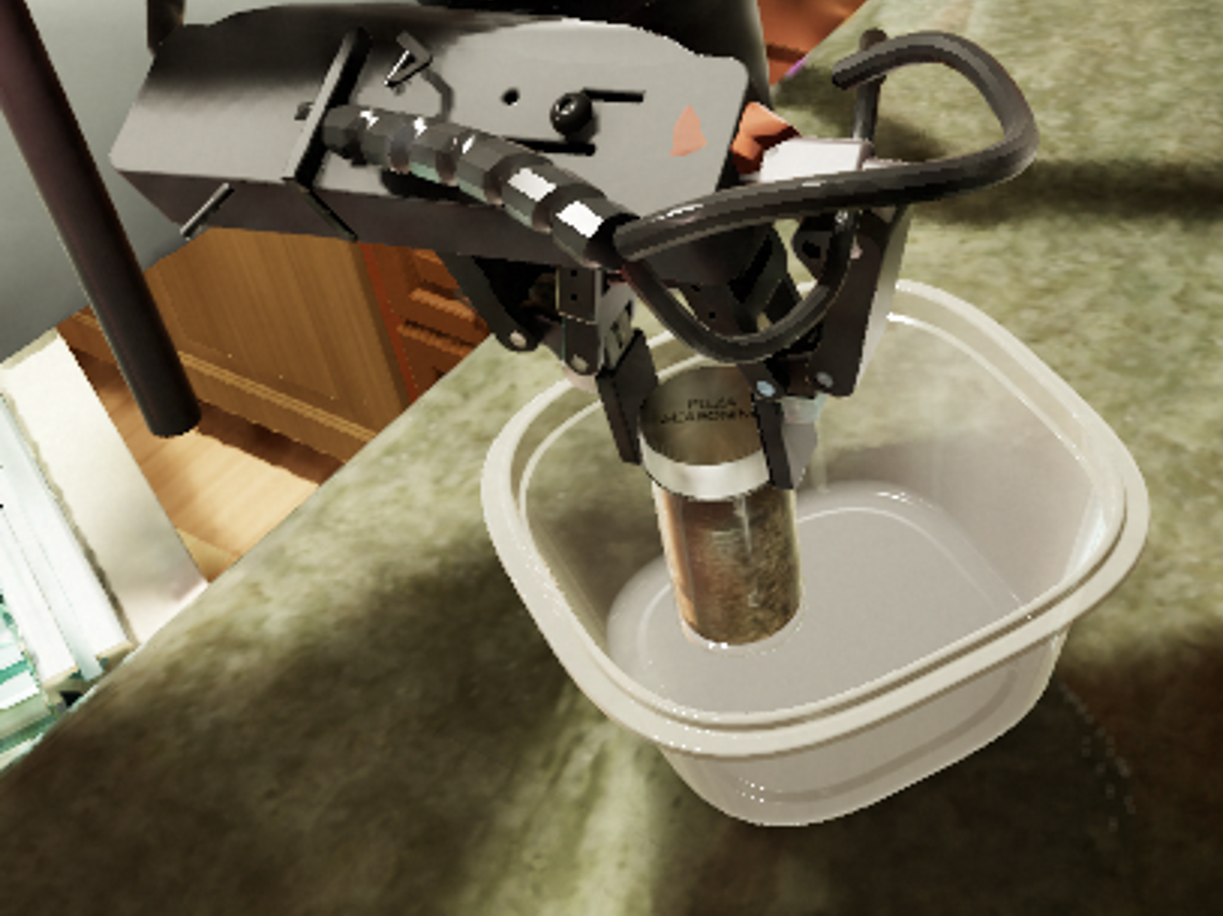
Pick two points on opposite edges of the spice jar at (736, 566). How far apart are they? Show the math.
True span ≈ 4.0 cm
Edges: (670, 574), (801, 559)
Span in pixels = sqrt((801 - 670)^2 + (574 - 559)^2) = 132 px
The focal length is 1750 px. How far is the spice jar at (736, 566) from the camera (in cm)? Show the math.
Depth = focal length * true span / span in pixels = 1750 * 4.0 / 132 = 53.0 cm
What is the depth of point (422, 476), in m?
0.701
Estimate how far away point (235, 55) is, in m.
0.354
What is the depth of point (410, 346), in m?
1.681
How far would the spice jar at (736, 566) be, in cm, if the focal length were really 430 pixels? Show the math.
Depth = focal length * true span / span in pixels = 430 * 4.0 / 132 = 13.0 cm
